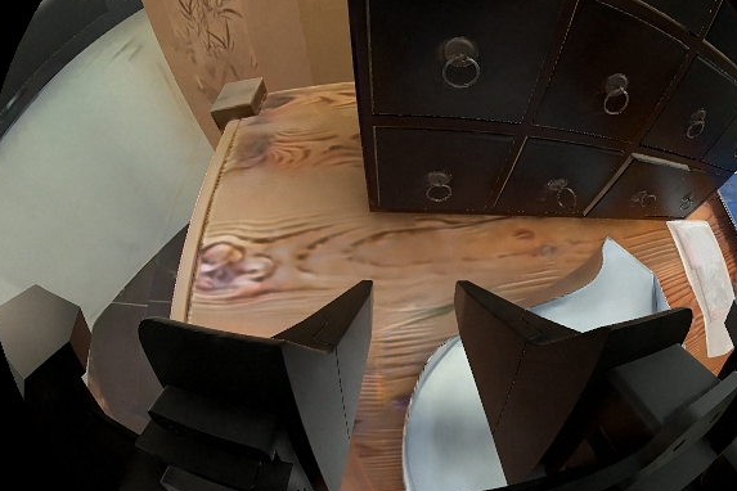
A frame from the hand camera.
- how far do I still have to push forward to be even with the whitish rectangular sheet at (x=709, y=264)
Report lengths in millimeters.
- 82mm ahead.
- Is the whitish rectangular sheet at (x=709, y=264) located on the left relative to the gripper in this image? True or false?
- false
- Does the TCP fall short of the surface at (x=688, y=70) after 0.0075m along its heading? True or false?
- true
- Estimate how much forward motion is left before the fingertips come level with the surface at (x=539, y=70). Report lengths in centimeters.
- Around 4cm forward.
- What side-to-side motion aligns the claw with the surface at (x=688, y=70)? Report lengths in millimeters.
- Roughly 177mm right for the surface at (x=688, y=70).
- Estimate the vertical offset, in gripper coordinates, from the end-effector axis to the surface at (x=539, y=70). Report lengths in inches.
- Shift 4in up.
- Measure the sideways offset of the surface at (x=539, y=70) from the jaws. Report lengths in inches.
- It's 3in right.
